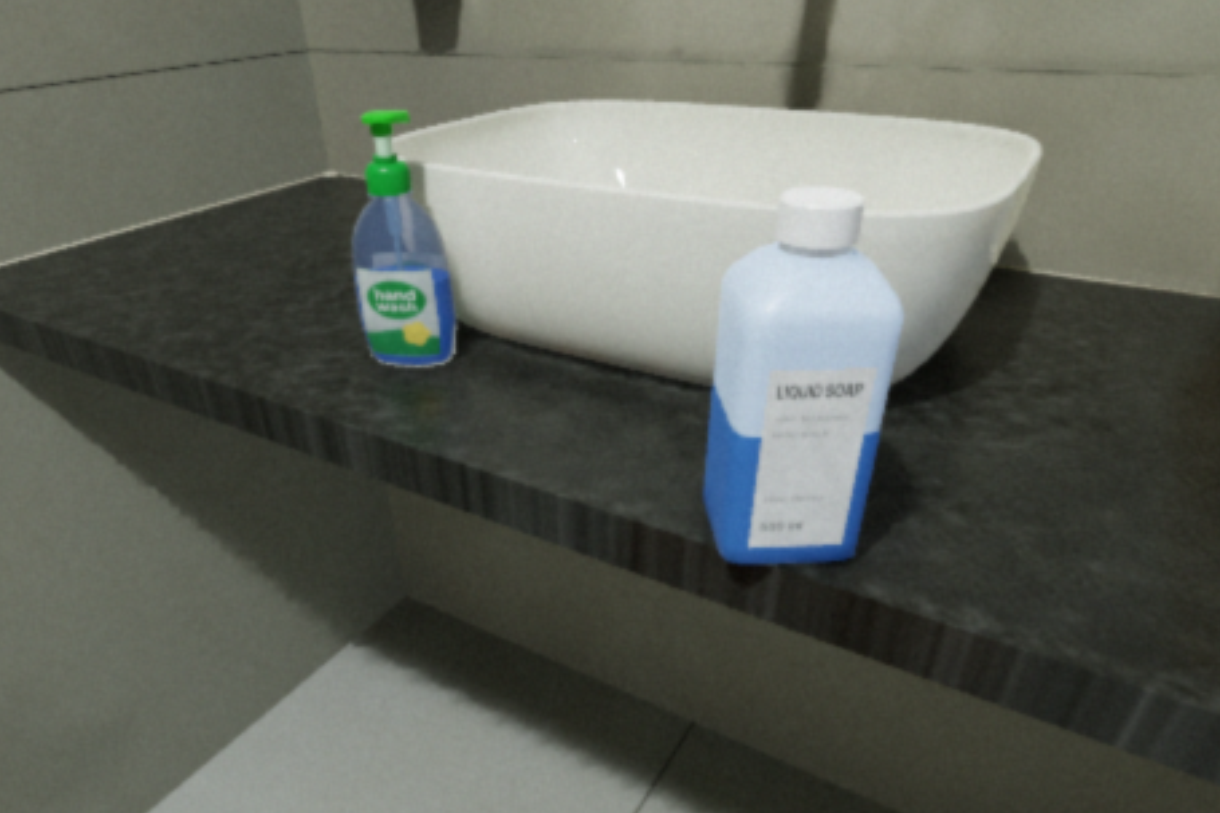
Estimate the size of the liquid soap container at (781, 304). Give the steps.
True size ≈ 14.3 cm
Opposite edges: (787, 563), (817, 249)
Size in pixels = √((817 - 787)² + (563 - 249)²) = 315 px
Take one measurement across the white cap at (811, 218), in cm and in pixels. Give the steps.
True size ≈ 3.2 cm
Opposite edges: (778, 218), (863, 218)
Size in pixels = 863 - 778 = 85 px
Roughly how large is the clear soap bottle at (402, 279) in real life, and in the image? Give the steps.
True size ≈ 11.4 cm
Opposite edges: (392, 196), (413, 364)
Size in pixels = √((413 - 392)² + (364 - 196)²) = 169 px
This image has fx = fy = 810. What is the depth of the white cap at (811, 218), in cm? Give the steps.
Depth = focal length · true size / size in pixels = 810 · 3.2 / 85 = 30.5 cm
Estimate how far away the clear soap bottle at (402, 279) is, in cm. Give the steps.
Depth = focal length · true size / size in pixels = 810 · 11.4 / 169 = 54.6 cm
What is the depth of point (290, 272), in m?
0.774
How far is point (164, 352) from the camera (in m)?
0.620
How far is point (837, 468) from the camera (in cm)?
35.7
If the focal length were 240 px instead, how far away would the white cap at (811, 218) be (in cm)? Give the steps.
Depth = focal length · true size / size in pixels = 240 · 3.2 / 85 = 9.0 cm
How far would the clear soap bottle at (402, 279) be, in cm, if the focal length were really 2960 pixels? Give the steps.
Depth = focal length · true size / size in pixels = 2960 · 11.4 / 169 = 199.7 cm
